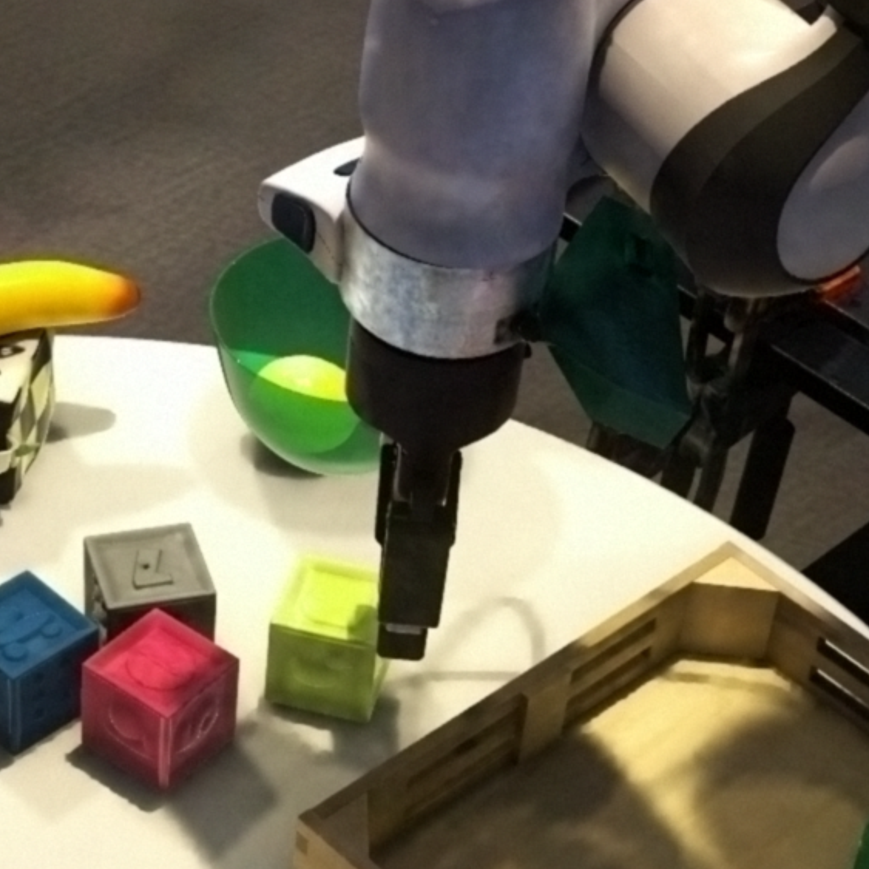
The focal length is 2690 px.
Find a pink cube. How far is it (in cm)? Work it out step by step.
Pixel: (170, 684)
Endpoints: (117, 764), (200, 634)
Apparent span = sqrt((200 - 117)^2 + (764 - 634)^2) = 154 px
Physical span ≈ 7.4 cm
Depth = focal length * physical span / apparent span = 2690 * 7.4 / 154 = 129.3 cm
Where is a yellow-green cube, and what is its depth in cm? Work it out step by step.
Pixel: (335, 628)
Endpoints: (315, 711), (347, 563)
Apparent span = sqrt((347 - 315)^2 + (711 - 563)^2) = 151 px
Physical span ≈ 7.5 cm
Depth = focal length * physical span / apparent span = 2690 * 7.5 / 151 = 133.6 cm
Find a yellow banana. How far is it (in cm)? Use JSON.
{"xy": [28, 295], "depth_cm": 139.8}
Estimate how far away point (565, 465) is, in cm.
149.1
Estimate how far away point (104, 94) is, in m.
3.040
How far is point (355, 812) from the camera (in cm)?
121.4
